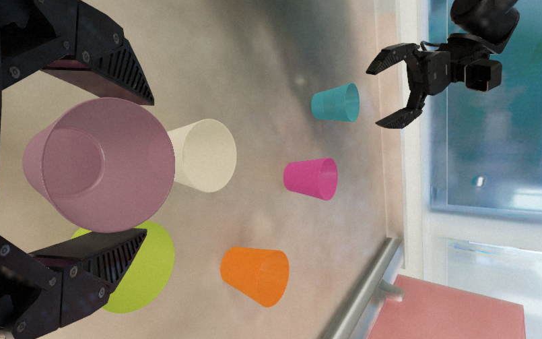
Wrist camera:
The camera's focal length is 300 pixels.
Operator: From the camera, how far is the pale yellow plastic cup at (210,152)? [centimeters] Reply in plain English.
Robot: Seen from the camera, the pale yellow plastic cup at (210,152) lies at a depth of 37.2 centimeters.
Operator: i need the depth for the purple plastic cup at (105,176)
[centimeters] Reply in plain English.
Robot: The z-distance from the camera to the purple plastic cup at (105,176) is 24.1 centimeters.
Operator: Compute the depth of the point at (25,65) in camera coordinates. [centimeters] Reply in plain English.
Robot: The point at (25,65) has a depth from the camera of 8.9 centimeters.
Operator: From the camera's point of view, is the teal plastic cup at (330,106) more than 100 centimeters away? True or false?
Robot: false
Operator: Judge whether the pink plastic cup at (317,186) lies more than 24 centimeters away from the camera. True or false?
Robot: true
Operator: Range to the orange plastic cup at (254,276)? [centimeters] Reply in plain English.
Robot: In this image, the depth of the orange plastic cup at (254,276) is roughly 39.9 centimeters.
